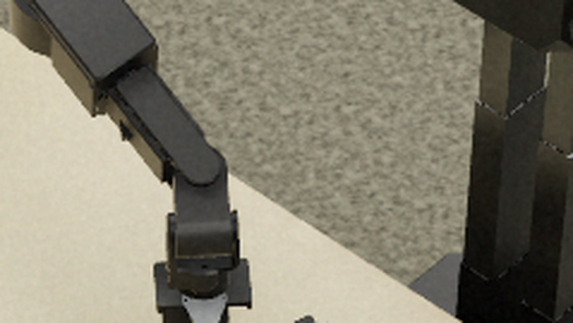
<question>Give me the range from the camera to point 519,321.</question>
<answer>Around 4.95 meters.</answer>
<question>Depth of point 190,92 from the viewer?</question>
<answer>Around 5.94 meters.</answer>
<question>What is the direct line distance between point 147,84 and point 459,230?</question>
<answer>Around 1.49 meters.</answer>
<question>Please tell me whether point 459,230 or point 562,41 is farther from the camera.</question>
<answer>Point 459,230.</answer>
<question>Tell me whether point 63,123 is closer to the camera than point 430,216. (yes/no)</question>
<answer>Yes.</answer>
<question>What distance is point 147,84 from the camera at?</question>
<answer>Around 4.32 meters.</answer>
<question>need distance point 430,216 to point 562,41</question>
<answer>Around 1.47 meters.</answer>
